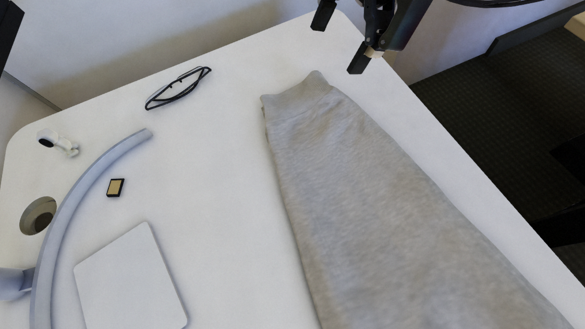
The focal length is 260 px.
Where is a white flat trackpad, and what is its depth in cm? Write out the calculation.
Pixel: (109, 287)
Edges: (85, 320), (174, 283)
Apparent span = √((174 − 85)² + (320 − 283)²) = 96 px
Actual span ≈ 12.0 cm
Distance from the camera = focal length × actual span / apparent span = 260 × 12.0 / 96 = 32.5 cm
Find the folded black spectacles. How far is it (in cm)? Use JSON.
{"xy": [165, 87], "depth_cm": 48.7}
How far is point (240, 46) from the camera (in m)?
0.551
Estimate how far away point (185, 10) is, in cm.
65.1
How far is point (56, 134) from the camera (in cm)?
44.5
